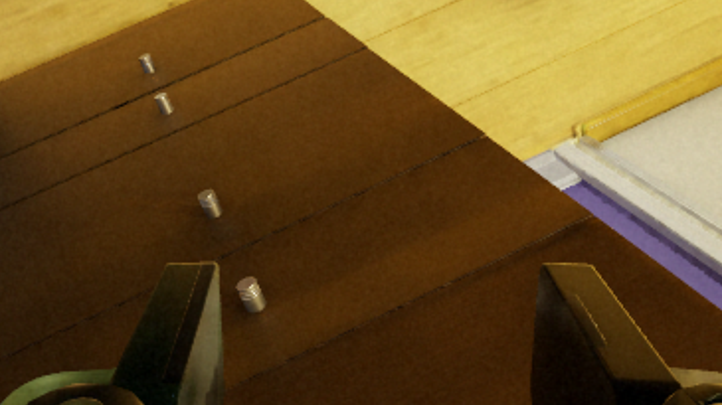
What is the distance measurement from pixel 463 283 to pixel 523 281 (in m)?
0.03

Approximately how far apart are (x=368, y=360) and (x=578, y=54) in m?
0.97

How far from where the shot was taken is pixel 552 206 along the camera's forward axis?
0.48 m

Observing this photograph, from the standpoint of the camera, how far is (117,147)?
759 millimetres

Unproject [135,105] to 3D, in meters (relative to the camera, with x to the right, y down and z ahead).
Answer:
(-0.208, -0.088, 0.834)

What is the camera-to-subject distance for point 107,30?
1072 millimetres

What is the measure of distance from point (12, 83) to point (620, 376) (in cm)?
102.0

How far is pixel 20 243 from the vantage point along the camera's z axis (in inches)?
25.84

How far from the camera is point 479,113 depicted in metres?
1.28

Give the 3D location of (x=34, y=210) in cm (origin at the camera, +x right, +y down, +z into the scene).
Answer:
(-25.5, 0.6, 70.2)

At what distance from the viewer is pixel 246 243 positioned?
0.55 meters

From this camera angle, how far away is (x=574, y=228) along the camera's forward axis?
1.521 ft

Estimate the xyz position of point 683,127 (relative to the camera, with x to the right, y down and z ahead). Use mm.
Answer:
(459, -106, 1314)

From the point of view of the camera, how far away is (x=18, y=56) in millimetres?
1050

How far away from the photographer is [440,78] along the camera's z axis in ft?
4.07
